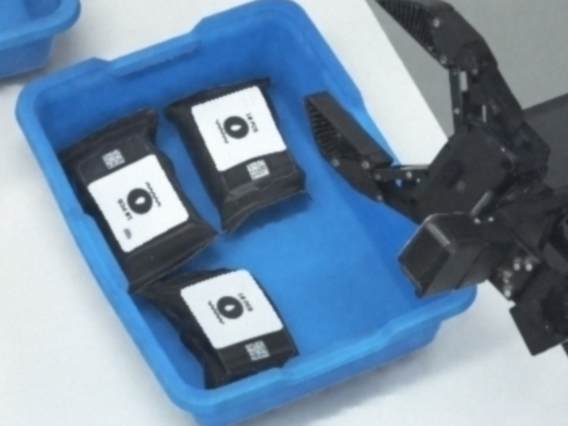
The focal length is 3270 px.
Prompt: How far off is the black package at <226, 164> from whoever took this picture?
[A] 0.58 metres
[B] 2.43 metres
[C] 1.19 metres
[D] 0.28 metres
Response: B

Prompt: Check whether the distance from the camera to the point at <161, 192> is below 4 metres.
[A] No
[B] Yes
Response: B

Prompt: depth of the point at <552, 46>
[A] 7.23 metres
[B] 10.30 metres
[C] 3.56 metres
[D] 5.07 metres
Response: C

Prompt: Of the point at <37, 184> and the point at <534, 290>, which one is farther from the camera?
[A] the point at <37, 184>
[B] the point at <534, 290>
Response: A

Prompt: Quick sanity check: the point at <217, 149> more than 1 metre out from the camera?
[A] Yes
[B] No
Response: A

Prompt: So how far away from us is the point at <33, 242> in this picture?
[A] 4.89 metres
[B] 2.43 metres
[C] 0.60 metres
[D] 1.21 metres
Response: B

